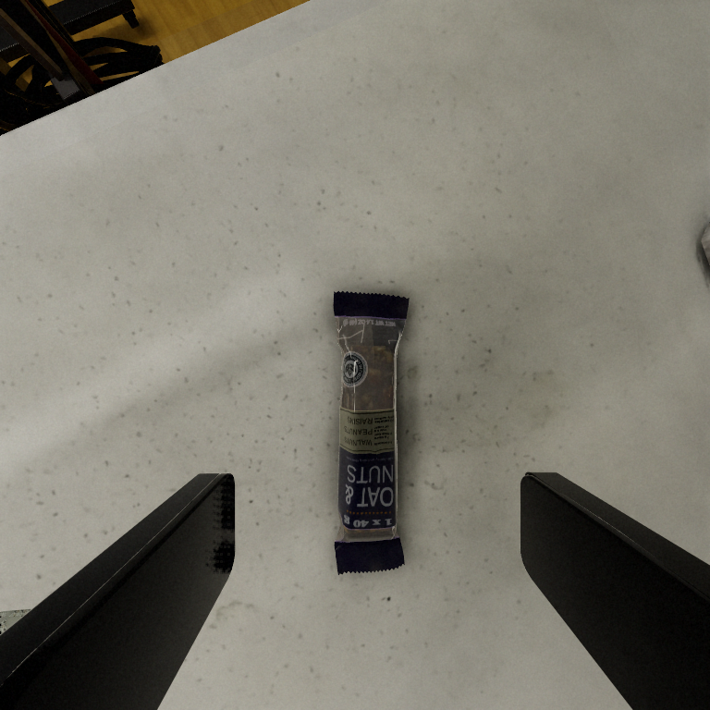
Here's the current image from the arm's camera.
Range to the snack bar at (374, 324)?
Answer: 14.7 cm
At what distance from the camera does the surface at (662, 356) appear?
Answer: 18.9 cm
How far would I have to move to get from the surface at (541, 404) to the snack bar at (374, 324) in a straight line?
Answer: 13.3 cm
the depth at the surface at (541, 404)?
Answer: 17.6 cm
